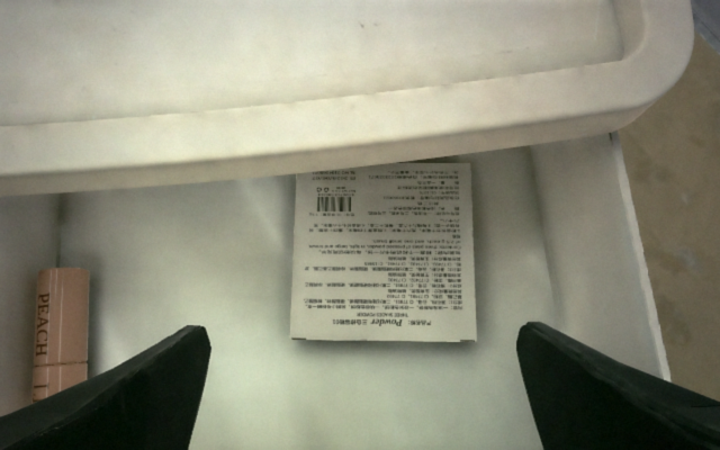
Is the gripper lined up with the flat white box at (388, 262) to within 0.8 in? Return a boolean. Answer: False
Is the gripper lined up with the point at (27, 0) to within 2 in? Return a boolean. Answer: False
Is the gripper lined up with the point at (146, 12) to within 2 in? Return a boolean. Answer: False
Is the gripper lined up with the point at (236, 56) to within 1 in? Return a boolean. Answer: False
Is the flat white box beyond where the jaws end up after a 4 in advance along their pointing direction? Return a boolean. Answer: False
